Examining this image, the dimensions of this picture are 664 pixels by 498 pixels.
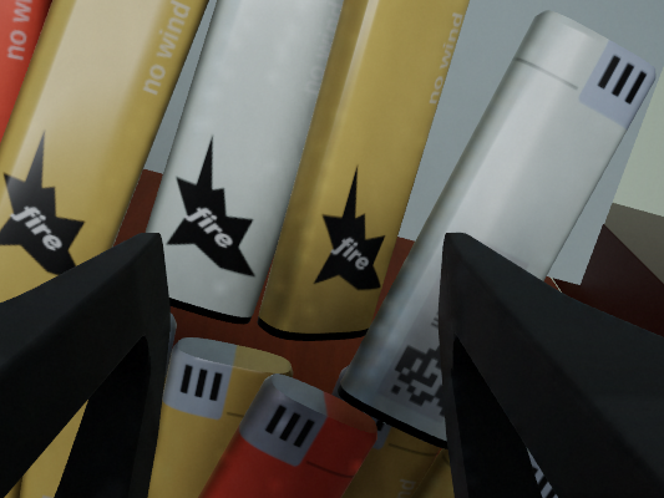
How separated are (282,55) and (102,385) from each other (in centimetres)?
7.9

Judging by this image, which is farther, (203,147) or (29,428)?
(203,147)

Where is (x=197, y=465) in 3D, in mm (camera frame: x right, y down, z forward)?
(-27, 44, 195)

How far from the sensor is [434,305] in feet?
0.579

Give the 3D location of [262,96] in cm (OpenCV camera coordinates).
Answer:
(-1.3, -2.7, 17.3)

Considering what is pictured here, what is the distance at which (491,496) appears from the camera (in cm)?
10.5

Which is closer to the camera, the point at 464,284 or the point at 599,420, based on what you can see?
the point at 599,420

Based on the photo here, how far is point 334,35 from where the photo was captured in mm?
165

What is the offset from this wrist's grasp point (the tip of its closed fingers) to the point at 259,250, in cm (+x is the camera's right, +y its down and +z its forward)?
(-1.0, -0.3, 5.7)

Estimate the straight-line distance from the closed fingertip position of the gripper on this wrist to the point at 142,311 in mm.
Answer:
24

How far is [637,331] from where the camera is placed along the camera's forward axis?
0.256ft

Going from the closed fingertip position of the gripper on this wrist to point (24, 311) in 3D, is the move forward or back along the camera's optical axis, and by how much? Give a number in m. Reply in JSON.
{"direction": "back", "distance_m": 0.042}

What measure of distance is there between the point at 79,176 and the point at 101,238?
0.040ft

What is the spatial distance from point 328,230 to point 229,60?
0.115 feet

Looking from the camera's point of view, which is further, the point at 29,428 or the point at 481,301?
the point at 481,301

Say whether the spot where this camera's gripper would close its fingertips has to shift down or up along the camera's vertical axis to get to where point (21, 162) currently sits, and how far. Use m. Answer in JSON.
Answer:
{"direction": "up", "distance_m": 0.019}

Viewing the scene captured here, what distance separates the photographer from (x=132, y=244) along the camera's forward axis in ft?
0.370

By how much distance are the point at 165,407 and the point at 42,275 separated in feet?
0.126

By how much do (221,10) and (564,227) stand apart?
0.073 meters

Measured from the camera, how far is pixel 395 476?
0.643 ft

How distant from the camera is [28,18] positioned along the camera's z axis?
0.169 m

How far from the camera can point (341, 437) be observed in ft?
0.599

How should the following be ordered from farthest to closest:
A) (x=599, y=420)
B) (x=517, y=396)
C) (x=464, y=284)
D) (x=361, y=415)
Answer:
(x=361, y=415)
(x=464, y=284)
(x=517, y=396)
(x=599, y=420)

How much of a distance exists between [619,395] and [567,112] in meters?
0.116

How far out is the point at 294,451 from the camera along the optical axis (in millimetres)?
183

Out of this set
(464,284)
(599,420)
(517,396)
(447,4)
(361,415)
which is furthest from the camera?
(361,415)

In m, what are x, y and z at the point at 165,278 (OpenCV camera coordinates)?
(-0.022, 0.004, 0.124)
